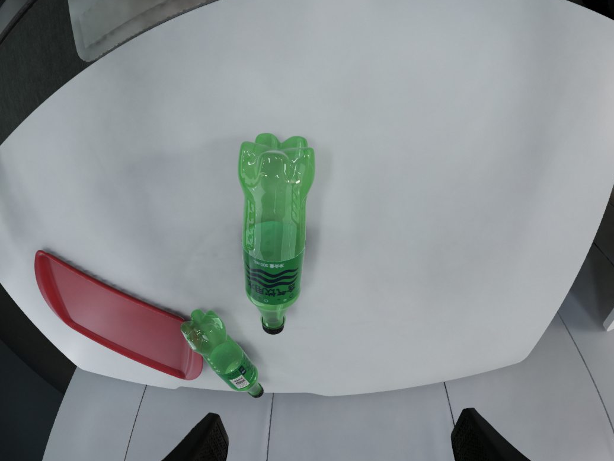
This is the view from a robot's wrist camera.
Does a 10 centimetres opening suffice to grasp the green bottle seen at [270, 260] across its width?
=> Yes
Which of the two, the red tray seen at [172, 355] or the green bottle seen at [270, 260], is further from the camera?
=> The red tray
